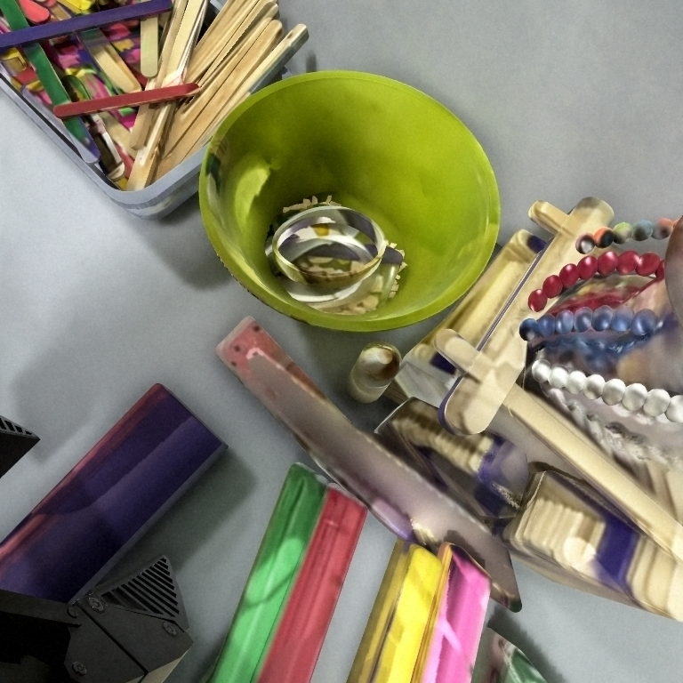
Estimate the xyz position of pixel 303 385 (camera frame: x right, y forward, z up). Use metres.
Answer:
(-0.018, 0.228, -0.021)

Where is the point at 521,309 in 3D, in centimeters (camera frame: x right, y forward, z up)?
(6.4, 16.9, 1.1)

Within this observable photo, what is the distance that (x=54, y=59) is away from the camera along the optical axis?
24.1cm

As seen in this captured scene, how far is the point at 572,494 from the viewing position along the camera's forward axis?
0.570 feet

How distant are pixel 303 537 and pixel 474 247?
0.142 m

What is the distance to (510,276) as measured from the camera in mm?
197

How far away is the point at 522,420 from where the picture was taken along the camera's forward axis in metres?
0.158

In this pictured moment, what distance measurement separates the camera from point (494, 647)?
0.653 feet

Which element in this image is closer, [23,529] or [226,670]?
[226,670]

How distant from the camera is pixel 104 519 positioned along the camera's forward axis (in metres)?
0.195

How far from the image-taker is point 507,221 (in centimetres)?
25.7

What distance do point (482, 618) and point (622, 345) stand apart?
0.115 meters

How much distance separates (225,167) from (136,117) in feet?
0.215

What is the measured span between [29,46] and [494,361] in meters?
0.257

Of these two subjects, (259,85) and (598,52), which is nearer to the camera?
(598,52)

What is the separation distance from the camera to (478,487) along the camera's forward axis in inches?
7.54

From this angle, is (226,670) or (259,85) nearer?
(226,670)

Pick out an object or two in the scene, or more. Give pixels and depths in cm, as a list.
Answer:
- green plastic bowl (355, 158): 26.1 cm
- long pale pink box (418, 518): 20.8 cm
- plain wooden stick (148, 166): 23.6 cm
